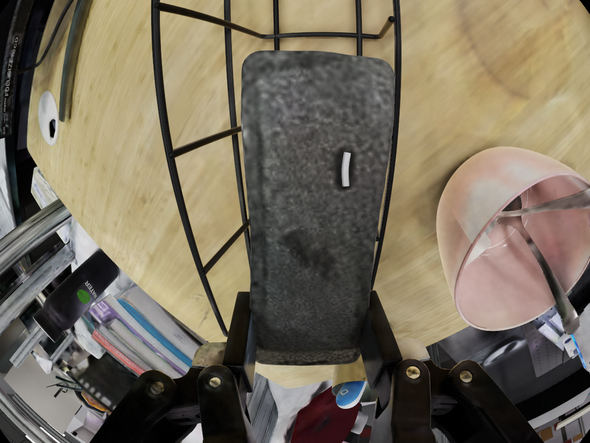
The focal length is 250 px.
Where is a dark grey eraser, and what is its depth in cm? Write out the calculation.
Position in the image: (332, 191)
Edge pixels: (248, 207), (380, 209)
Size in the image = sqrt((380 - 248)^2 + (209 - 207)^2) = 132 px
Real size: about 4.3 cm
Depth = focal length * real size / size in the image = 250 * 4.3 / 132 = 8.1 cm
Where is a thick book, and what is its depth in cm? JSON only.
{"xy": [156, 363], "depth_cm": 44.2}
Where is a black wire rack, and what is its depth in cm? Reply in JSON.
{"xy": [160, 95], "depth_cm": 8.2}
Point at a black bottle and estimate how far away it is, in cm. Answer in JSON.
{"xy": [89, 273], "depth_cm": 38.3}
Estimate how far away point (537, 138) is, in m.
0.133
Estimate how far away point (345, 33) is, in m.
0.137
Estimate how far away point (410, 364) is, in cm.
6.2
